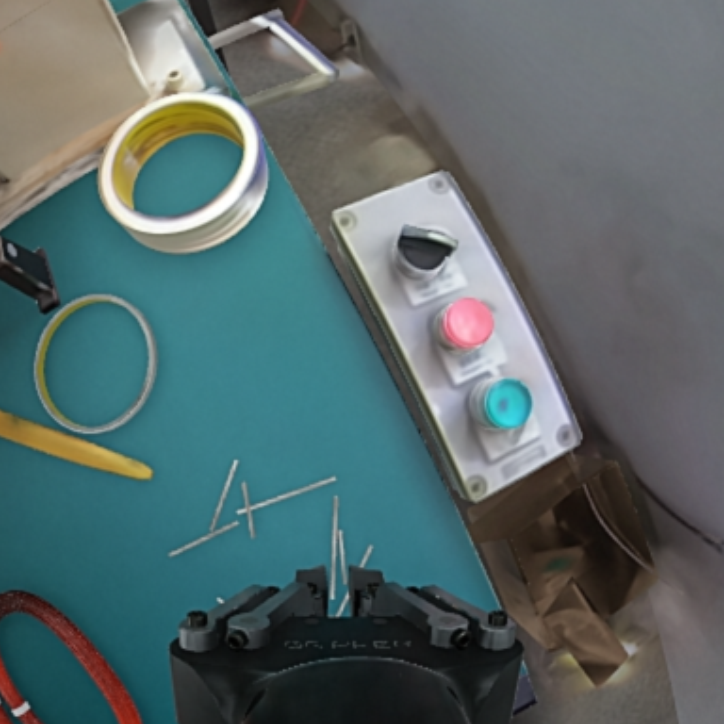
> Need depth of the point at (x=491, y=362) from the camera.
About 244 millimeters from the camera.
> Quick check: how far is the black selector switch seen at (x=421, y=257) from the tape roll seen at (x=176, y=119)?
Roughly 172 millimeters in a straight line.
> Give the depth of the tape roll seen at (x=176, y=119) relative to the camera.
249 millimeters, roughly.
